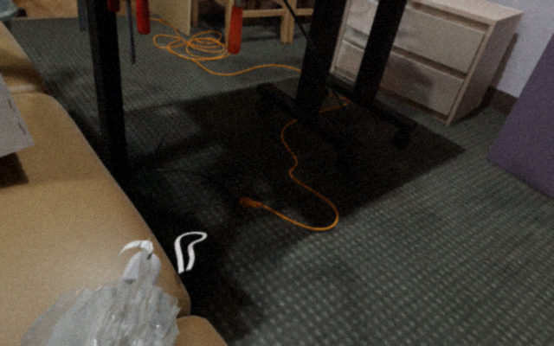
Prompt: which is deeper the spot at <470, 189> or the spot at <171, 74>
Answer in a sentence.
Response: Depth comparison of the spot at <470, 189> and the spot at <171, 74>: the farther is the spot at <171, 74>.

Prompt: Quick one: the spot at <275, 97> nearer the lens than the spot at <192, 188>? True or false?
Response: false

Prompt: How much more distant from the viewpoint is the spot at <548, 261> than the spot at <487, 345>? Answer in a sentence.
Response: The spot at <548, 261> is farther from the camera than the spot at <487, 345> by 1 ft.

